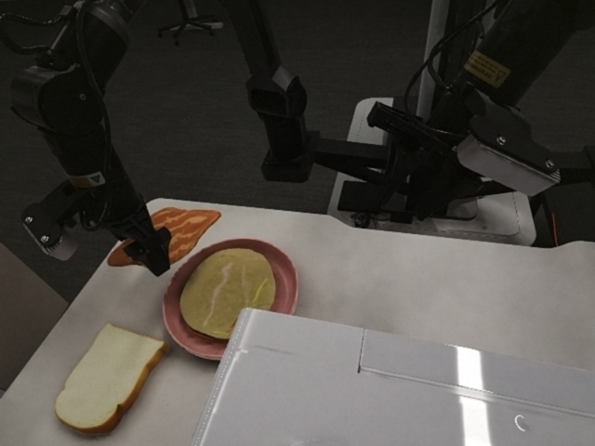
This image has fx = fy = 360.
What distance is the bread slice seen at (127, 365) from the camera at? 49.8 cm
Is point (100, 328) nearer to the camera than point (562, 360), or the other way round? Point (562, 360)
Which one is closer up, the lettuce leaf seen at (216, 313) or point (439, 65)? The lettuce leaf seen at (216, 313)
